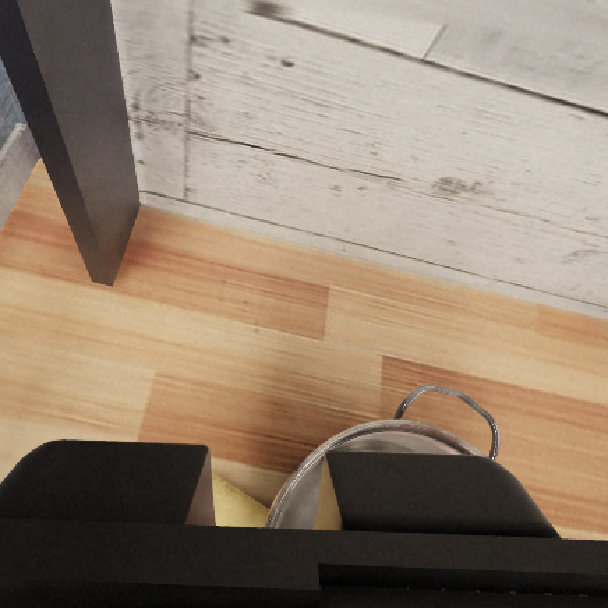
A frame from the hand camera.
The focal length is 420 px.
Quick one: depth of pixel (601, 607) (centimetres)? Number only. 3.5
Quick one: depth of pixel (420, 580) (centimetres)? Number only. 3.5
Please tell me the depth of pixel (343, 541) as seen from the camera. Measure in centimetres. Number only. 3.6
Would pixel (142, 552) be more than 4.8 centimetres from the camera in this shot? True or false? false
